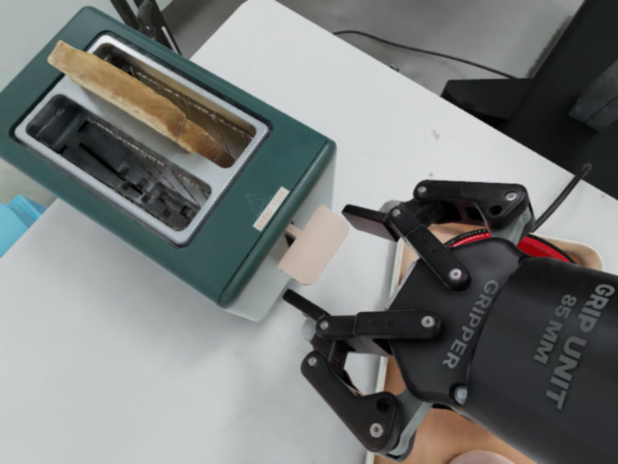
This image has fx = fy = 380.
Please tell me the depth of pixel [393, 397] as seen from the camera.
~15.9 centimeters

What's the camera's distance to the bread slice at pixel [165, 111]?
~20.6 centimeters

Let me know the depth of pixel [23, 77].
~25.5 centimeters

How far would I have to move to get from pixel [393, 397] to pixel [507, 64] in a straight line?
~116.3 centimeters

